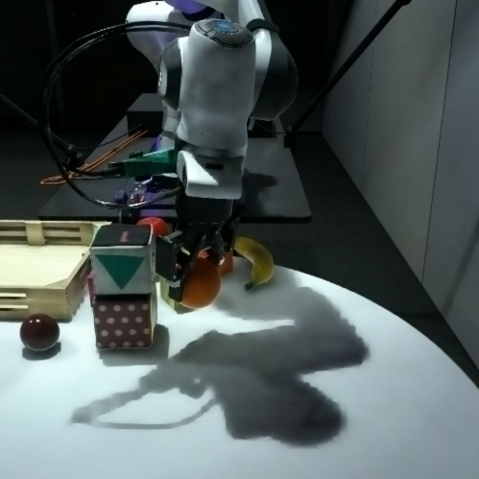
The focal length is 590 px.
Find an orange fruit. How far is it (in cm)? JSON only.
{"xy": [205, 287], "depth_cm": 78.0}
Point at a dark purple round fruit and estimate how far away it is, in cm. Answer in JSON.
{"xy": [47, 334], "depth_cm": 81.1}
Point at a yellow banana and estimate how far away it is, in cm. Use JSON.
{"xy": [262, 256], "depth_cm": 103.3}
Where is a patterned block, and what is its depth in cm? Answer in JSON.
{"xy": [135, 320], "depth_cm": 81.6}
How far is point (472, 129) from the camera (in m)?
2.04
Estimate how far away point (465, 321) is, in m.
2.12
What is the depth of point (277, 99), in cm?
76.3
